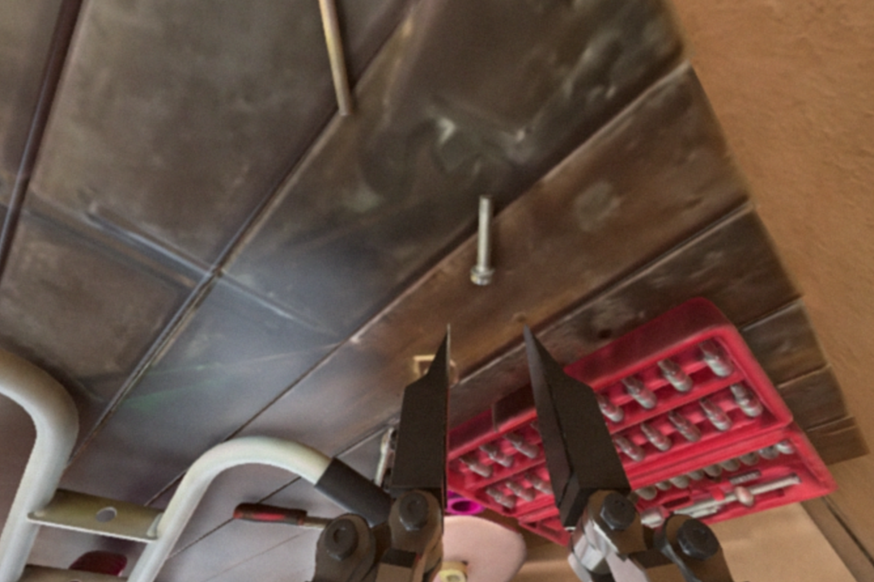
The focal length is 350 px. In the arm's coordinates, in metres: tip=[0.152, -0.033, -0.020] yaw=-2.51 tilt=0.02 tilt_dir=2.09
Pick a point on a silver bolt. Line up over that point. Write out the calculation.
Silver bolt: at (479, 276)
Going straight down, the gripper lands at: (479, 254)
Gap right in the image ≈ 0.000 m
Gap up in the image ≈ -0.010 m
Image right, in the arm's axes = (cos(yaw), sin(yaw)) = (cos(-2.51), sin(-2.51)) = (-0.807, -0.590)
Image up, in the arm's axes = (-sin(yaw), cos(yaw)) = (0.590, -0.807)
Move = gap right × image right + gap up × image up = 0.000 × (-0.807, -0.590) + (-0.010) × (0.590, -0.807) = (-0.006, 0.008) m
Target = tip + move = (0.152, -0.033) + (-0.006, 0.008) = (0.146, -0.025) m
Length of the move = √((-0.006)² + 0.008²) = 0.010 m
Lined up before moving (within 0.02 m)? 0.010 < 0.02, so yes
